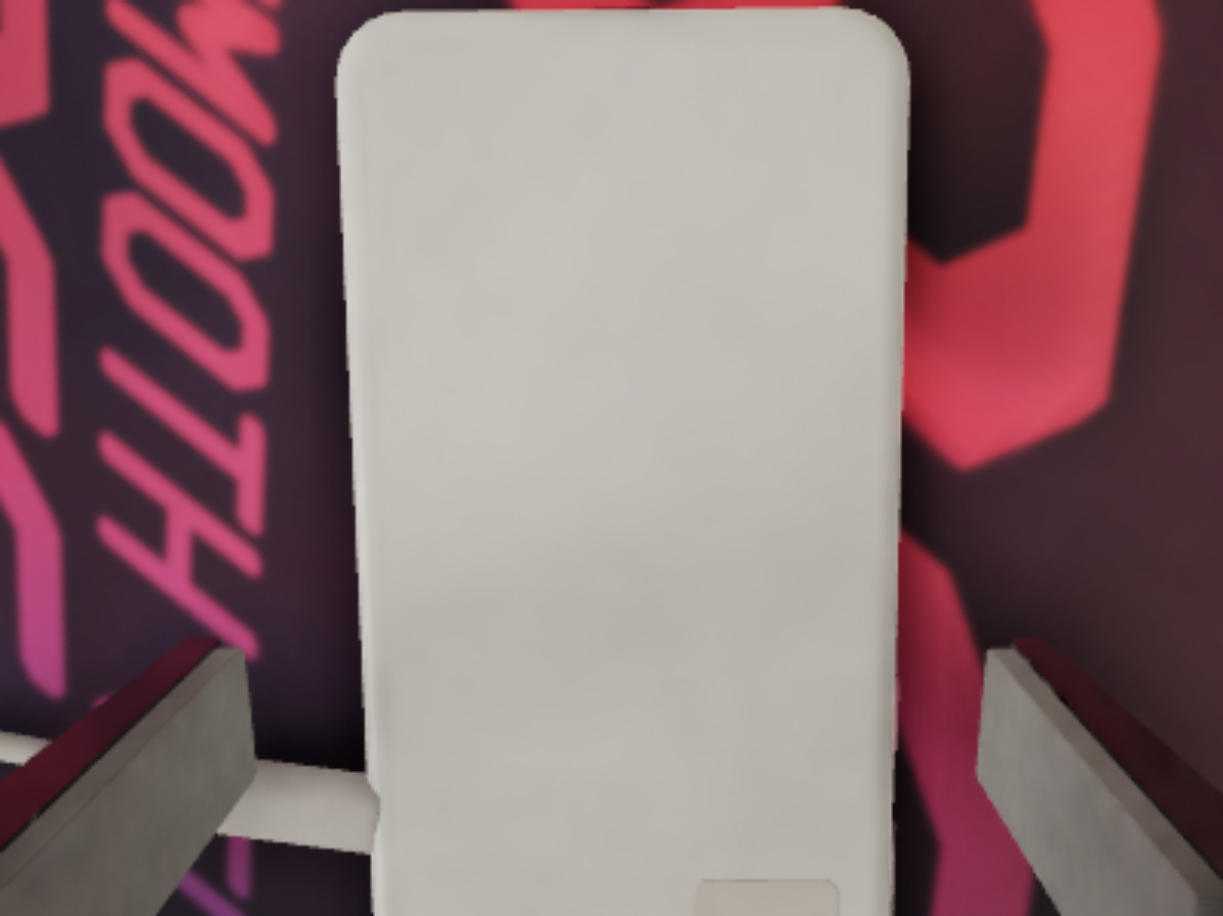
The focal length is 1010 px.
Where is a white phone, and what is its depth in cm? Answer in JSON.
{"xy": [593, 730], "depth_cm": 13.5}
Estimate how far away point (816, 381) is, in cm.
13.0
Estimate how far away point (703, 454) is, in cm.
13.1
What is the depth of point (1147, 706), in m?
0.145
